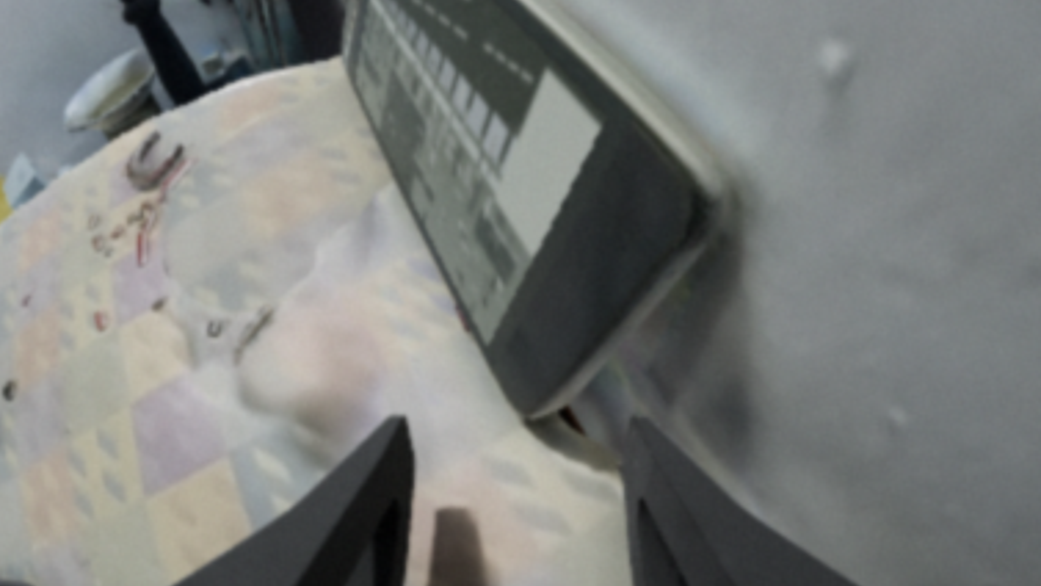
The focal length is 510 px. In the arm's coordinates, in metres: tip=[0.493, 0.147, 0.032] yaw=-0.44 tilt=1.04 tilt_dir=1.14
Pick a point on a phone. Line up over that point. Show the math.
Phone: pixel (490, 181)
Where the gripper would land: (520, 459)
Gap right in the picture ≈ -0.005 m
Gap up in the picture ≈ 0.046 m
Picture right, in the arm's axes = (cos(yaw), sin(yaw)) = (cos(-0.44), sin(-0.44)) = (0.905, -0.426)
Picture up, in the arm's axes = (-sin(yaw), cos(yaw)) = (0.426, 0.905)
Move = gap right × picture right + gap up × picture up = -0.005 × (0.905, -0.426) + 0.046 × (0.426, 0.905) = (0.015, 0.044) m
New position = tip + move = (0.493, 0.147) + (0.015, 0.044) = (0.508, 0.191) m
Distance to move = √(0.015² + 0.044²) = 0.046 m
Already lined up (within 0.02 m)? 0.046 ≥ 0.02, so no
